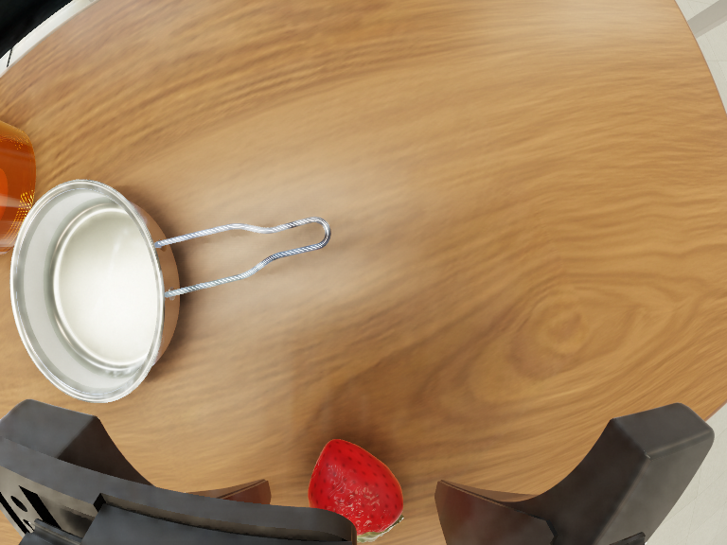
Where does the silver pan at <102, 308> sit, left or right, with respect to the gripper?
Looks like left.
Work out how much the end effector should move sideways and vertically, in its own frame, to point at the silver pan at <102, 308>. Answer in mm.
It's 122 mm left and 67 mm up in the gripper's frame.
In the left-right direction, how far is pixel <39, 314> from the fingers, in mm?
159 mm left or so.
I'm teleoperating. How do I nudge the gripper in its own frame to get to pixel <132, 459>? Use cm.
In the end effector's frame, the offset from the fingertips to pixel <132, 459> is 12.0 cm left, 1.4 cm down and 1.8 cm forward.
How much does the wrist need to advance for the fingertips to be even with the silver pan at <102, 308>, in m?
Around 0.037 m forward.
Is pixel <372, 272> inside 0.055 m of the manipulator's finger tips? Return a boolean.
false
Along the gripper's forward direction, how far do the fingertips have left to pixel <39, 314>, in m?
Roughly 0.024 m ahead of the tips.
